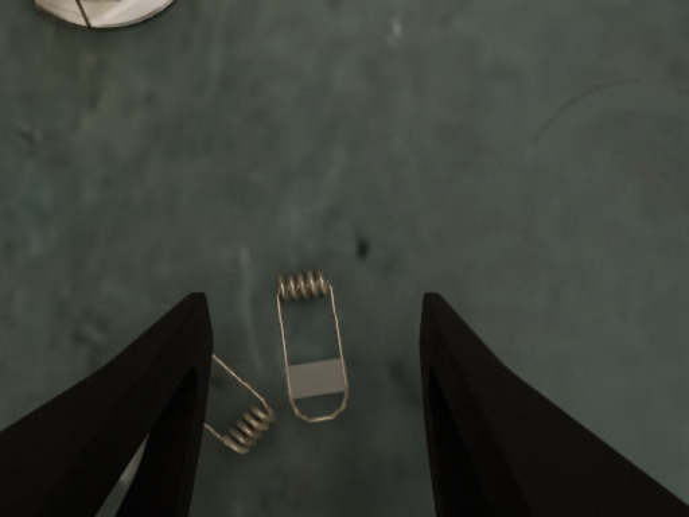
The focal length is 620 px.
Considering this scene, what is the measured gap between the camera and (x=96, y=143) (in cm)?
17.3

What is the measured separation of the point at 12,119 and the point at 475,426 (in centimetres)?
15.7

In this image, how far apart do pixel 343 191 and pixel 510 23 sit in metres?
0.07

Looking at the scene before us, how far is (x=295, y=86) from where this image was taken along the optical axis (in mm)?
176

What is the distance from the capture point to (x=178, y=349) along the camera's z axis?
0.339ft

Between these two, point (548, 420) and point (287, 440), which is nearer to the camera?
point (548, 420)

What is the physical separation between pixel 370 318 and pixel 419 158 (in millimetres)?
47

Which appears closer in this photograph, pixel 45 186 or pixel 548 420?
pixel 548 420

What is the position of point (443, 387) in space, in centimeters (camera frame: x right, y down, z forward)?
(1.6, 2.1, 10.1)

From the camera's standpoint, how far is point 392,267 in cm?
17.2

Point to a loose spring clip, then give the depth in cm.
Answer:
[310,387], 16.6 cm

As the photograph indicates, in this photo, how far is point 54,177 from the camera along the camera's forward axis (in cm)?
17.2

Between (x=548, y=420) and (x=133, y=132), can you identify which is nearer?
(x=548, y=420)

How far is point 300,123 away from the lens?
0.574 ft

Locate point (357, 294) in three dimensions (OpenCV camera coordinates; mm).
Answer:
(4, 10, 171)

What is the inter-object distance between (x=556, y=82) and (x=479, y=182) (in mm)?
37

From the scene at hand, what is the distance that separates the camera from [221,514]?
6.49 inches

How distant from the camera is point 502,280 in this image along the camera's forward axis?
172mm
